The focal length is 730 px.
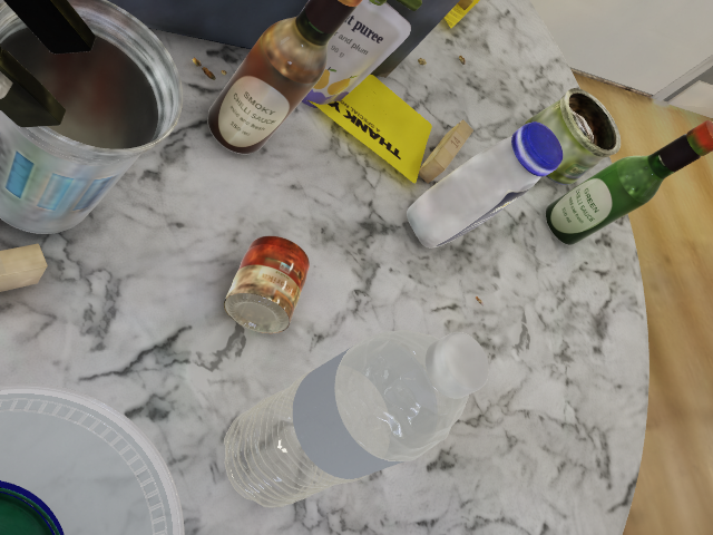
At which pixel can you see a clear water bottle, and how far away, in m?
(294, 428), 0.378 m

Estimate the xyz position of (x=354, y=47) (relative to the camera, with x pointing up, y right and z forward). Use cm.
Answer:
(17.3, -0.1, 57.6)

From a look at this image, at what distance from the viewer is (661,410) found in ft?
6.546

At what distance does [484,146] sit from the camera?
2.431 feet

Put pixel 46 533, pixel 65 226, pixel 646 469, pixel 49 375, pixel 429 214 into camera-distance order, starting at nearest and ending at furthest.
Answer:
pixel 46 533
pixel 49 375
pixel 65 226
pixel 429 214
pixel 646 469

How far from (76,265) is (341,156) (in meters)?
0.250

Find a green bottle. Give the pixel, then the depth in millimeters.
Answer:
[566, 217], 724 millimeters

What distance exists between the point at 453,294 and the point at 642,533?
1.411 m

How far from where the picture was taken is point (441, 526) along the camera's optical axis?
0.520 m

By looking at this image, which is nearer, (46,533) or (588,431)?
(46,533)

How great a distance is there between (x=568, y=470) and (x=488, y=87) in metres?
0.406

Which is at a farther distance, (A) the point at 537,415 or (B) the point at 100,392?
(A) the point at 537,415

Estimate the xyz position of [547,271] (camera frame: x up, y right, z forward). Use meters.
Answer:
(-0.004, 0.185, 0.713)

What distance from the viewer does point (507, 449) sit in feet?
1.922

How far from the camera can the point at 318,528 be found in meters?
0.466

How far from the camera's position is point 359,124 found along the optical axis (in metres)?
0.642

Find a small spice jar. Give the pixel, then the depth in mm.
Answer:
(257,305), 474 mm

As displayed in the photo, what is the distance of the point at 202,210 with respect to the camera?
0.519 m

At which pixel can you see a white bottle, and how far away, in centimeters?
(464, 196), 56.5 centimeters

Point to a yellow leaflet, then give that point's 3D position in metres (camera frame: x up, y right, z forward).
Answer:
(392, 123), at (0.132, 0.033, 0.672)

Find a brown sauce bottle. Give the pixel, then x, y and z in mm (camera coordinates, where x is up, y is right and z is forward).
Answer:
[264,88], at (121, -62, 496)

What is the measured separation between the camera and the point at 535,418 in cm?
61.8

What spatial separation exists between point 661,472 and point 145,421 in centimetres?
176.6
